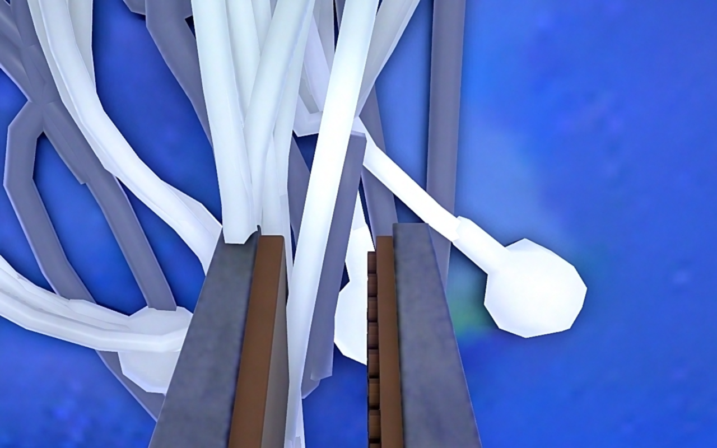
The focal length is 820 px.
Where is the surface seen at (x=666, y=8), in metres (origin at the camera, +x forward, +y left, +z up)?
(0.121, -0.045, 0.032)

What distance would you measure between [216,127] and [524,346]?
3.06 inches

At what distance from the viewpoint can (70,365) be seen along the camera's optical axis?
5.86 inches

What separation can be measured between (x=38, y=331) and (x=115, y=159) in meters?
0.03

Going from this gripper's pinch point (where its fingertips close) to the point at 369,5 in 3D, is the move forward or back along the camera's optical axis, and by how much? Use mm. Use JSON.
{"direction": "back", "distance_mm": 19}

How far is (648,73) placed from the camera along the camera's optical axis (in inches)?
4.91

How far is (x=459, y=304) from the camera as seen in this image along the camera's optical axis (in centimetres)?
14.2

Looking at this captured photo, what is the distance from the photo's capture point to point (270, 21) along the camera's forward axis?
0.305ft

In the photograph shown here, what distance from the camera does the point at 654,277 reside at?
13.9 cm

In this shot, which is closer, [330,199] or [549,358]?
[330,199]

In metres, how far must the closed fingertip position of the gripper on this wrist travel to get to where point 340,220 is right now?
0.01

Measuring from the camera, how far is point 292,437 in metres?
0.11

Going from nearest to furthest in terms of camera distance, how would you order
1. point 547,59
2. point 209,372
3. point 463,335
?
point 209,372
point 547,59
point 463,335

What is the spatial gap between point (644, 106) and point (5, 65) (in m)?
0.10

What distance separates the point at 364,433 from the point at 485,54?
7.4 centimetres

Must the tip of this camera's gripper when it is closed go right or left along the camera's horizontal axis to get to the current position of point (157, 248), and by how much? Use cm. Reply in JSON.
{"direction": "left", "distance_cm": 3.0}

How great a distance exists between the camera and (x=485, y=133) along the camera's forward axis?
12.9cm

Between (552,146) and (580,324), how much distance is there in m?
0.03

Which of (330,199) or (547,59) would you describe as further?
(547,59)

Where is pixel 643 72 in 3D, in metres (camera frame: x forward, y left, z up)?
(0.125, -0.043, 0.023)

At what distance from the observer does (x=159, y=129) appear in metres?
0.13

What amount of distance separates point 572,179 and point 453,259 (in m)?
0.02

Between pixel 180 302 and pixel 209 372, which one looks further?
pixel 180 302

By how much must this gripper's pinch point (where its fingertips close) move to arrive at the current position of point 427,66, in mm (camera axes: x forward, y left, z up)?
(20, -14, 34)

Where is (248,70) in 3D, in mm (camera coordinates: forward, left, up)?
(92, 12, 17)

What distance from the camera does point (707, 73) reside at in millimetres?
124

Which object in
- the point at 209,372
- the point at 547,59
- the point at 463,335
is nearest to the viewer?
the point at 209,372
